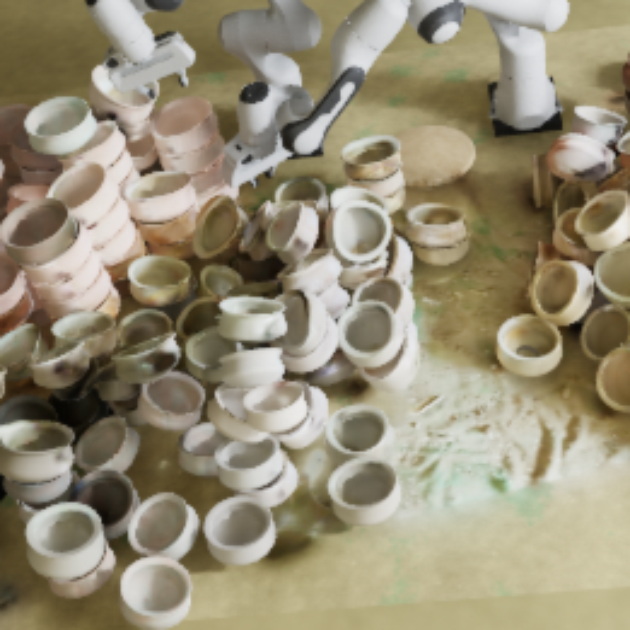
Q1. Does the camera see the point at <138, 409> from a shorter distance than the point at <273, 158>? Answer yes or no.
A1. Yes

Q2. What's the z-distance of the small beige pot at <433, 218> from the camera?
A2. 3.2 metres

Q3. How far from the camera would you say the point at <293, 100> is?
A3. 3.2 metres

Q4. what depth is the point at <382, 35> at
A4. 3.1 metres

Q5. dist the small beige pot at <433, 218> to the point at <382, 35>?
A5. 0.4 metres

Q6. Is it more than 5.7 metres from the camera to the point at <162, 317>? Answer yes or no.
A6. No

